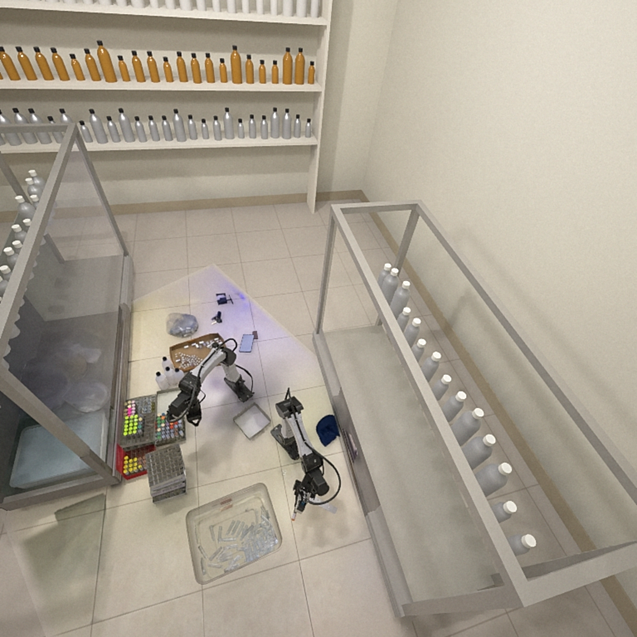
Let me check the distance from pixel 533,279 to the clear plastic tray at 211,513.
6.2 feet
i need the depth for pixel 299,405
4.9 feet
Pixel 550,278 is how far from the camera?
5.2 feet
